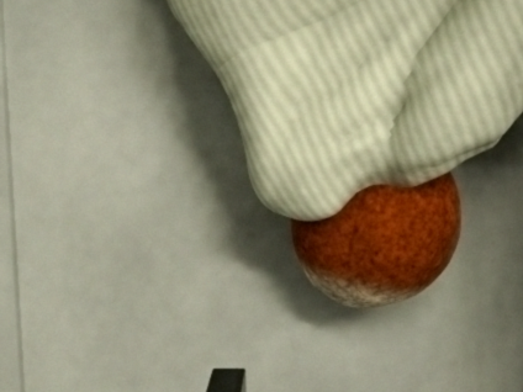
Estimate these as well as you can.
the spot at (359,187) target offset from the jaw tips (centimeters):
left 1.0, up 2.5, forward 12.0
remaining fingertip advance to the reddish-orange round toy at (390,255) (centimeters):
11.6
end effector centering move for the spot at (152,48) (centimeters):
left 10.2, up 7.7
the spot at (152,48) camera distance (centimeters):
34.0
